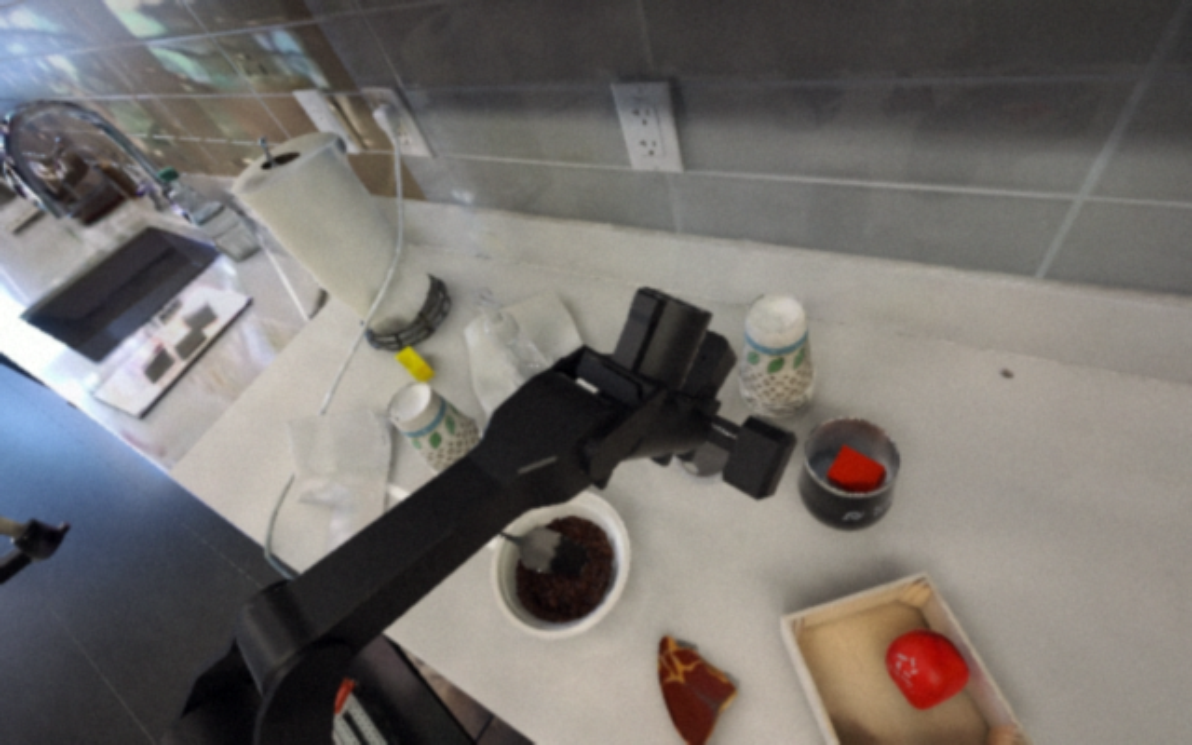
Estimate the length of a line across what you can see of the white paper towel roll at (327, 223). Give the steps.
True size ≈ 14.6 cm
Endpoints: (292, 256), (366, 188)
Size in pixels = sqrt((366 - 292)^2 + (256 - 188)^2) = 100 px
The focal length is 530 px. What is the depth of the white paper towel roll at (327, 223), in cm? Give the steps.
Depth = focal length * true size / size in pixels = 530 * 14.6 / 100 = 77.4 cm
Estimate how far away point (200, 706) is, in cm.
27.1
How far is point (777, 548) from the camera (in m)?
0.565
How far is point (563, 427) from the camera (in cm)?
31.7
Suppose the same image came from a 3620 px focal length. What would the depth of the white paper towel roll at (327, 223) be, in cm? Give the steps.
Depth = focal length * true size / size in pixels = 3620 * 14.6 / 100 = 528.5 cm
